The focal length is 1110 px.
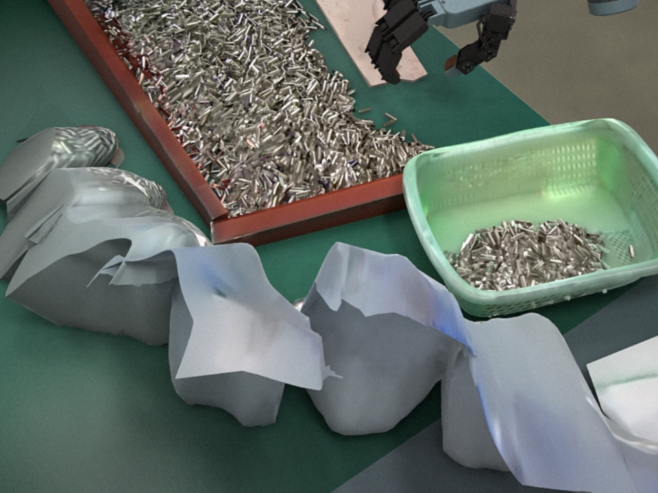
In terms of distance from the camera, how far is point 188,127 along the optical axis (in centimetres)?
135.6

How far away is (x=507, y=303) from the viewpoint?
121.1 centimetres

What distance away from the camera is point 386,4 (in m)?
1.374

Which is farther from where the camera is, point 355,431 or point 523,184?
point 523,184

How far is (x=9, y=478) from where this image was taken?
107.0cm

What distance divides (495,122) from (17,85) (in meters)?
0.612

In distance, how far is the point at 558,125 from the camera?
1324 millimetres

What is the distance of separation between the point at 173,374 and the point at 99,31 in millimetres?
536

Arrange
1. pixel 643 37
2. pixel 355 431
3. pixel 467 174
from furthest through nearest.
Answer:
pixel 643 37, pixel 467 174, pixel 355 431

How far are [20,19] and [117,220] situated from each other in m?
0.503

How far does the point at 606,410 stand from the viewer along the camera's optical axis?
3.744 ft

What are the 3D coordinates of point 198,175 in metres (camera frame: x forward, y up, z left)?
(1.302, 0.083, 0.153)

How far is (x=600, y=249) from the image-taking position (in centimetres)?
130.2

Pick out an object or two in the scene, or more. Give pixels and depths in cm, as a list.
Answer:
- red brown bar [245, 229]: 126.1 cm

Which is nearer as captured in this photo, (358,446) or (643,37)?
(358,446)

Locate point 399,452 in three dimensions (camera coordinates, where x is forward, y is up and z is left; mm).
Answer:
(1124, -208, -71)

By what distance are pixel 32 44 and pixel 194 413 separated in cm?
60.2

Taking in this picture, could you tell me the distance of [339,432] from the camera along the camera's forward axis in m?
1.121
